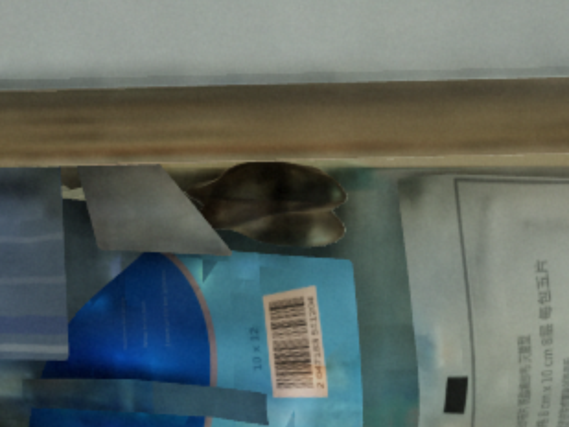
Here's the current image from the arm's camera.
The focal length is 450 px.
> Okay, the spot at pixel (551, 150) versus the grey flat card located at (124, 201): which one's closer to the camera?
The spot at pixel (551, 150).
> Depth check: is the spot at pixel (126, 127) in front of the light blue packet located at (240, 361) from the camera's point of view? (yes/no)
Yes.
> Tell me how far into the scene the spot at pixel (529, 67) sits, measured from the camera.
5.3 cm.
